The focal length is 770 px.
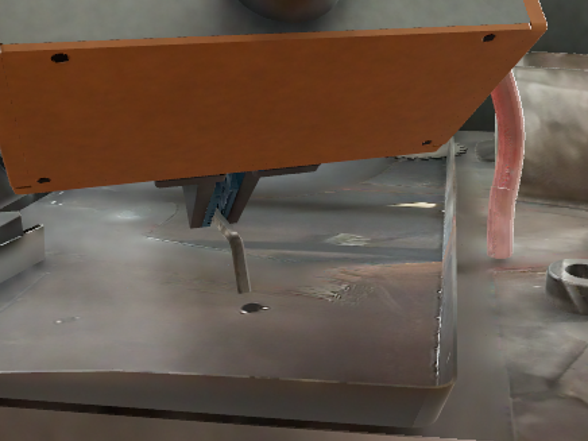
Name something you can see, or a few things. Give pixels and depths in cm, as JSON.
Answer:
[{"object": "pinkish hose", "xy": [506, 162], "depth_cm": 47.4}]

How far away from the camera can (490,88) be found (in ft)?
0.846

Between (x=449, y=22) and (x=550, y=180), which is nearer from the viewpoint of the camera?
(x=449, y=22)

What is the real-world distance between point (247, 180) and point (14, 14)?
0.142 metres

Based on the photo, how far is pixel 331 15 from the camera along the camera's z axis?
210 mm

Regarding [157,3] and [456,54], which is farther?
[456,54]

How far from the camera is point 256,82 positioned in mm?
223

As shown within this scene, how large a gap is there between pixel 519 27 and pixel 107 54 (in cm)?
11.7

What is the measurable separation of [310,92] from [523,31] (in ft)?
0.218

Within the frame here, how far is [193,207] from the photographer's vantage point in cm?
33.8

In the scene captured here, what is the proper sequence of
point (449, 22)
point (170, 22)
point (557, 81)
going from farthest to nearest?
point (557, 81)
point (449, 22)
point (170, 22)

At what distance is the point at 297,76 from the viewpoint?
224 millimetres

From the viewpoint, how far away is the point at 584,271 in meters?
0.439

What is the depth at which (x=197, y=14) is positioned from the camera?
201 millimetres

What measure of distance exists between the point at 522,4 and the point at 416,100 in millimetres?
47

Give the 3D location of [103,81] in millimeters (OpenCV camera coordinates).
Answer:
(-49, -36, 206)

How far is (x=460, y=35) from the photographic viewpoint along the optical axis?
8.65 inches

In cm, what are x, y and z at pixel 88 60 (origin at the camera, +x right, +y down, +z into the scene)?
(-5.0, -4.0, 19.5)
